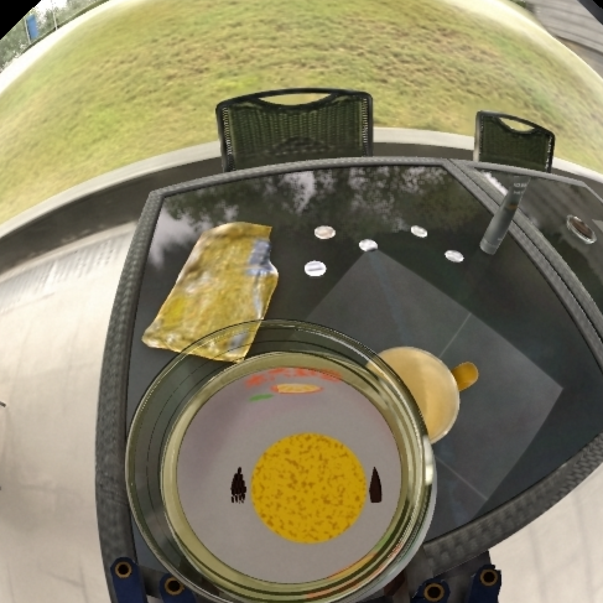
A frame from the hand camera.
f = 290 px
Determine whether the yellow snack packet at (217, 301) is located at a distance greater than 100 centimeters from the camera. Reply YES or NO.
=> NO
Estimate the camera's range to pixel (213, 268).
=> The camera is 42.4 centimeters from pixel (213, 268).
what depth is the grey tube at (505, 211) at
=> 37.8 centimeters or so.
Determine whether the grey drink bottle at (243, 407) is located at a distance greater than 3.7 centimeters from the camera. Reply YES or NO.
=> YES
